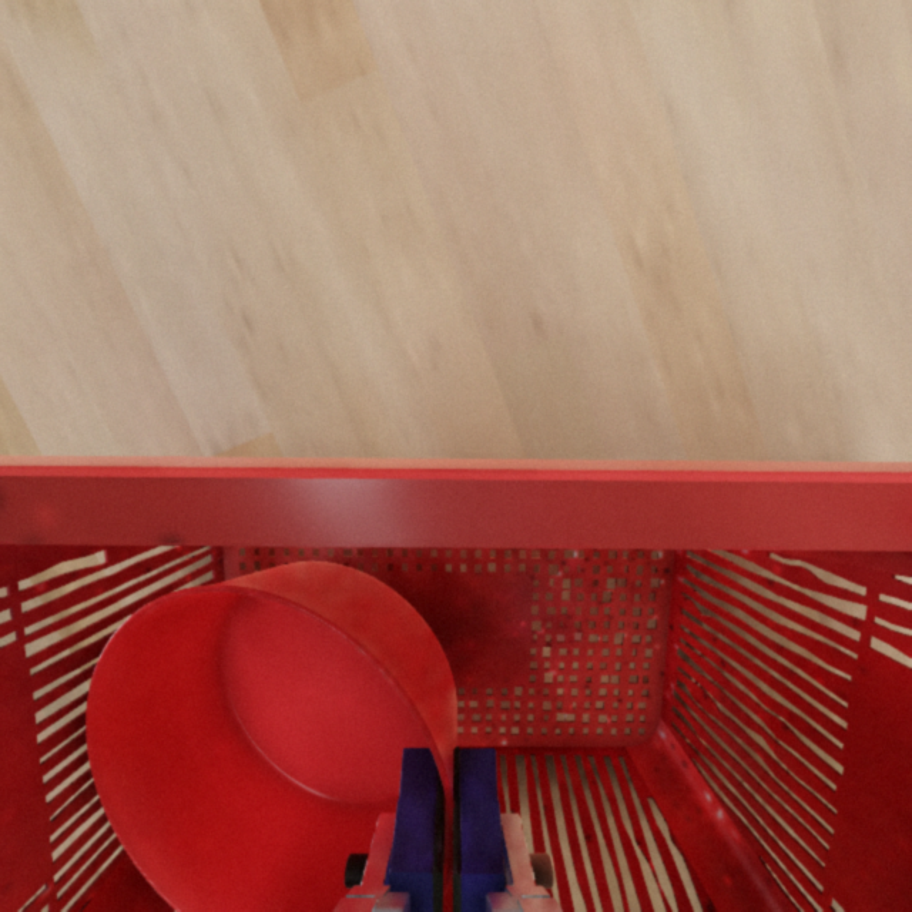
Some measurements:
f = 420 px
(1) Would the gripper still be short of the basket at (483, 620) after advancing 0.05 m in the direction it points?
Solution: Yes.
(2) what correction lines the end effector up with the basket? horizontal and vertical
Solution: 0.015 m to the right and 0.006 m up.
